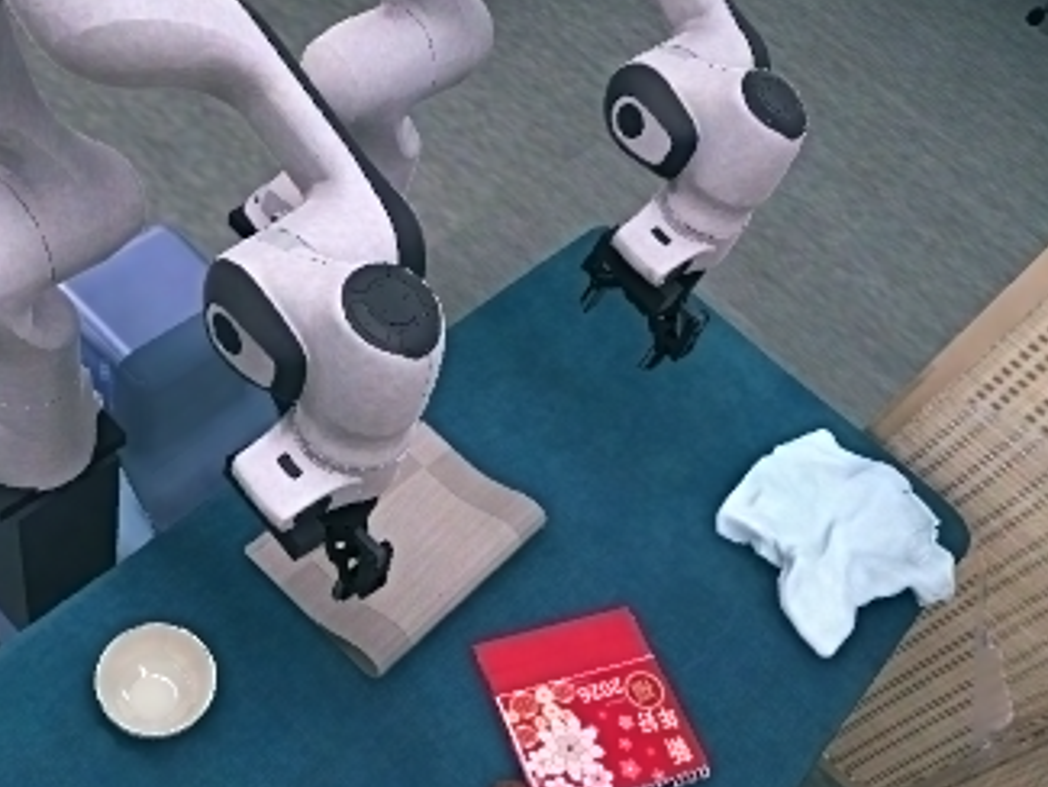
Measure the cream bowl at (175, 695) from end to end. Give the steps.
Actual size ≈ 11.7 cm
Edge pixels: (97, 680), (215, 680)
Apparent size = 215 − 97 = 118 px
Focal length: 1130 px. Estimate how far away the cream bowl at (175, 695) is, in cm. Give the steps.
Depth = focal length × actual size ÷ apparent size = 1130 × 11.7 ÷ 118 = 112.0 cm
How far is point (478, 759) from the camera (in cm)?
122.2
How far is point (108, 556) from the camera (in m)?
1.50
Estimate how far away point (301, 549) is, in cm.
82.4
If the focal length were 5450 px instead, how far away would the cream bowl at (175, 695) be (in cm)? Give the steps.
Depth = focal length × actual size ÷ apparent size = 5450 × 11.7 ÷ 118 = 540.4 cm
